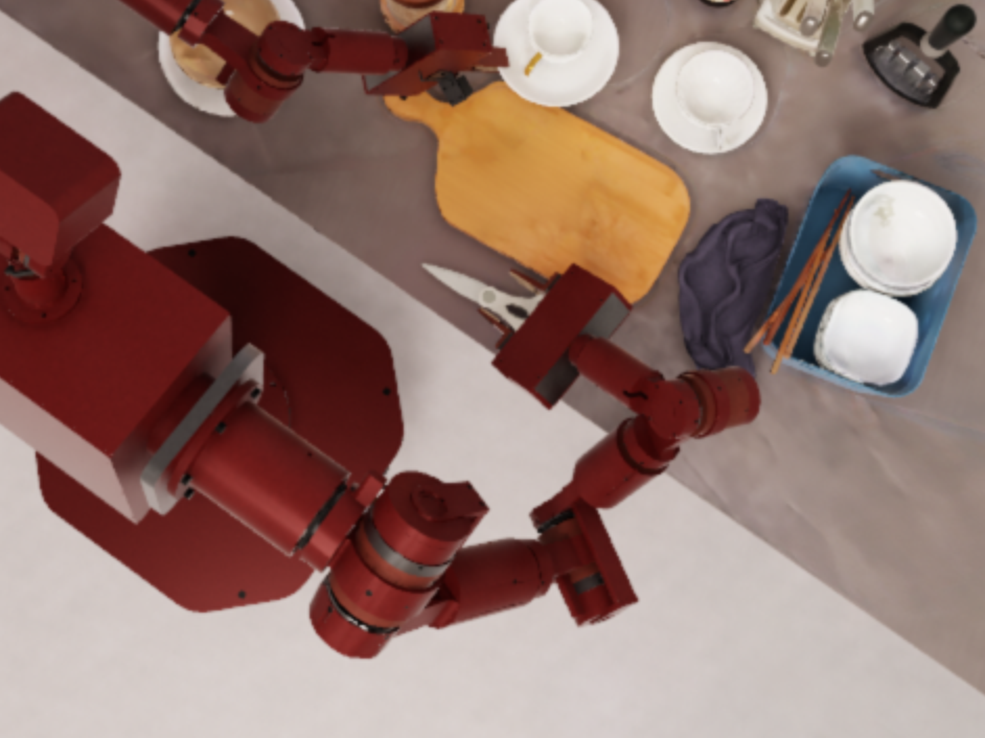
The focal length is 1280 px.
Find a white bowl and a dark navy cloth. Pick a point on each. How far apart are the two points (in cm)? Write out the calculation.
White bowl: pixel (898, 214), depth ~ 142.9 cm
Dark navy cloth: pixel (735, 247), depth ~ 151.0 cm
Offset in the image plane ~ 16.9 cm
Depth offset = 151.0 - 142.9 = 8.1 cm
Distance = sqrt(offset in the image plane**2 + depth offset**2) = sqrt(16.9**2 + 8.1**2) = 18.7 cm
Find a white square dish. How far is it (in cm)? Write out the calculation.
Position in the image: (862, 348)
Edge pixels: (828, 323), (913, 351)
Size in the image = sqrt((913 - 828)**2 + (351 - 323)**2) = 89 px
Real size ~ 9.6 cm
Depth = focal length * real size / size in the image = 1280 * 9.6 / 89 = 138.1 cm
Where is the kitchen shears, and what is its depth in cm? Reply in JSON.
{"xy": [490, 297], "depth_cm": 149.7}
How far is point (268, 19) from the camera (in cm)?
151.7
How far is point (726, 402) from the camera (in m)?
1.23
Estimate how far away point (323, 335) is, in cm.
217.9
